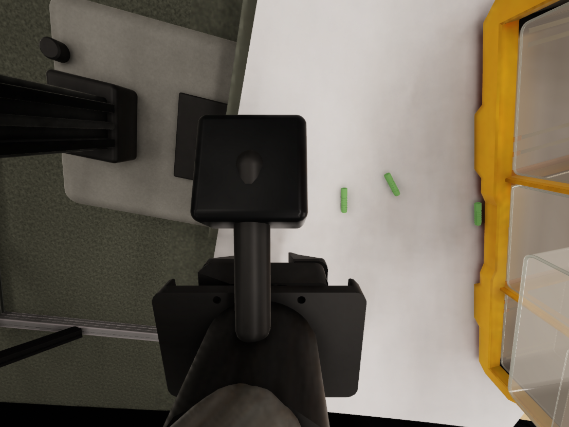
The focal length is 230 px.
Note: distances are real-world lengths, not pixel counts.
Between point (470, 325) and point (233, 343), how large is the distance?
1.103ft

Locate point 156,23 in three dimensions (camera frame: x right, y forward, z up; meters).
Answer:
(-0.277, 0.519, 0.410)

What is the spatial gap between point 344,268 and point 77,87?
23.64 inches

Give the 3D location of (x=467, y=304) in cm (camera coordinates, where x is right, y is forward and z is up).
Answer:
(22.2, 27.5, -11.1)

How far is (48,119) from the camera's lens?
0.352 metres

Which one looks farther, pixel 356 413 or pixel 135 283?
pixel 135 283

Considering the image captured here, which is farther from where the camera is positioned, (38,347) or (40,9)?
(38,347)

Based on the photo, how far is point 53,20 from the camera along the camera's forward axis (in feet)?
1.667

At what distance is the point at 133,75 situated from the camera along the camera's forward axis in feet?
1.772

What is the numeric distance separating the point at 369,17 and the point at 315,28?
0.139 feet

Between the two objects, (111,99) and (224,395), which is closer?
(224,395)

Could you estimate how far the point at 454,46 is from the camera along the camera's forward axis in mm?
191

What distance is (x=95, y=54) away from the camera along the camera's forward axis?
1.724ft

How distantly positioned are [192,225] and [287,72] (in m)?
0.765

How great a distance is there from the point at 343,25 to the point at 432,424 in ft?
5.064

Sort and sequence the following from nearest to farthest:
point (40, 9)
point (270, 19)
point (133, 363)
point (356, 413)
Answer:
1. point (270, 19)
2. point (356, 413)
3. point (40, 9)
4. point (133, 363)

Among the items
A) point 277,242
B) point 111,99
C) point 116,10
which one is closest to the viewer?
point 277,242

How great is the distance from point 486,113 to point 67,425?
177.3 centimetres

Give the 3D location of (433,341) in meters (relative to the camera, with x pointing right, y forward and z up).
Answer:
(0.191, 0.292, -0.165)

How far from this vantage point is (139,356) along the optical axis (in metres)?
1.048

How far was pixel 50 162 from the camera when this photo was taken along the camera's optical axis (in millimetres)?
777

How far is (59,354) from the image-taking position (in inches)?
40.43

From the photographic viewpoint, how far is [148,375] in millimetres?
1086
